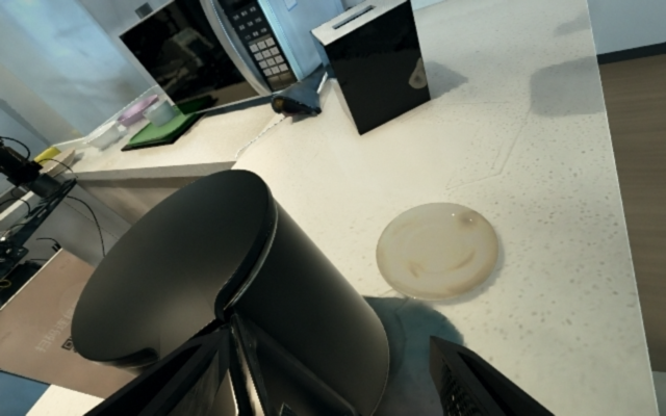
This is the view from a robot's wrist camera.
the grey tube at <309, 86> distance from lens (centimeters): 69
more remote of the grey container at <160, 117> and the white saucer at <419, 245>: grey container
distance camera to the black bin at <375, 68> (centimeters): 44
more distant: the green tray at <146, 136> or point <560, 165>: green tray at <146, 136>
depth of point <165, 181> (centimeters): 92
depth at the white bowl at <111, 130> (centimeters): 124
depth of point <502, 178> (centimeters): 33
